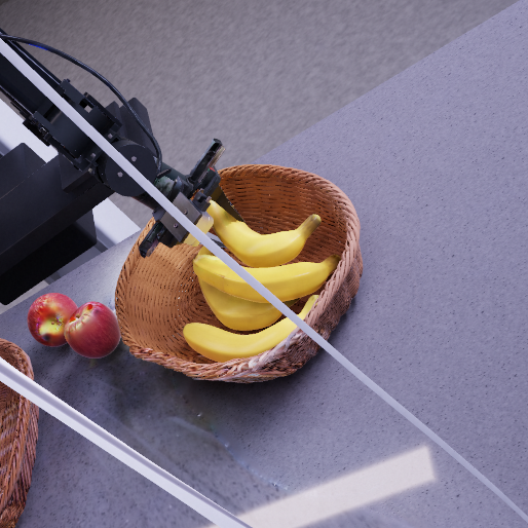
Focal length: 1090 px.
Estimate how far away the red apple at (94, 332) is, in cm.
151.8
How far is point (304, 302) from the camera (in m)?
1.328
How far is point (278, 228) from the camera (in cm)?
142.4
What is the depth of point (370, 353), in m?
1.220
